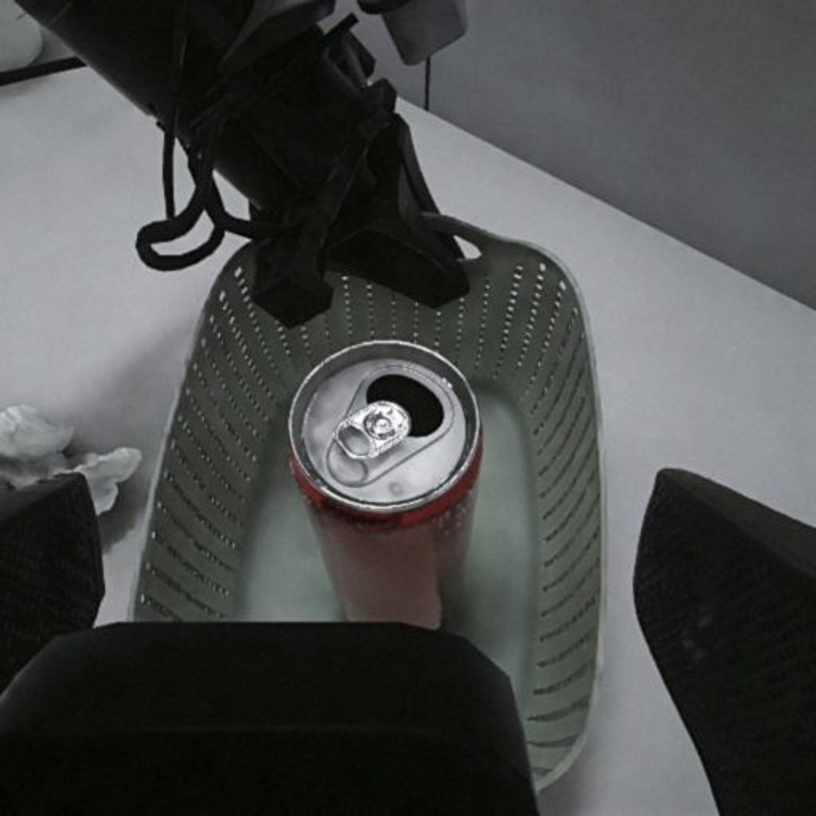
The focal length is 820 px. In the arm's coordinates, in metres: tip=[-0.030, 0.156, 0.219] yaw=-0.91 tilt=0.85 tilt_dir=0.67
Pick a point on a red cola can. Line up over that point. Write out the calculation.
Red cola can: at (408, 499)
Where the gripper would land: (397, 745)
Gap right in the picture ≈ 0.005 m
Gap up in the picture ≈ 0.043 m
Picture right, in the arm's axes = (cos(yaw), sin(yaw)) = (cos(-0.91), sin(-0.91)) = (0.614, -0.790)
Picture up, in the arm's axes = (-sin(yaw), cos(yaw)) = (0.790, 0.614)
Move = gap right * picture right + gap up * picture up = 0.005 * (0.614, -0.790) + 0.043 * (0.790, 0.614) = (0.037, 0.022) m
New position = tip + move = (-0.030, 0.156) + (0.037, 0.022) = (0.007, 0.178) m
Distance to move = sqrt(0.037^2 + 0.022^2) = 0.043 m
Lined up already (within 0.02 m)? 0.043 >= 0.02, so no
